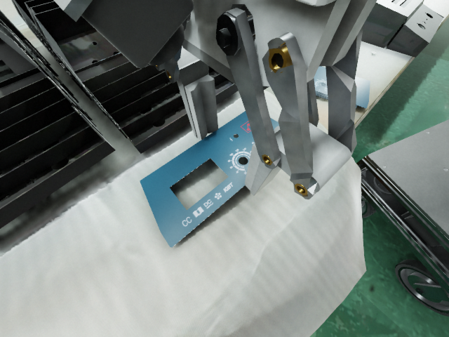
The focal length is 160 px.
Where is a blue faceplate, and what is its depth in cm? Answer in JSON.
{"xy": [174, 217], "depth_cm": 12.4}
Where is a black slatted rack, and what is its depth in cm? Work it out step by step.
Pixel: (71, 123)
Endpoints: (34, 131), (44, 148)
Span in the image = √((44 − 34)² + (148 − 131)²) = 20 px
True span ≈ 1.8 cm
Distance = focal length × true span / span in the image = 160 × 1.8 / 20 = 14.4 cm
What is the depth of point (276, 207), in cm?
14.7
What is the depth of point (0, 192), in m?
0.127
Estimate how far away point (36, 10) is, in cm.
20.1
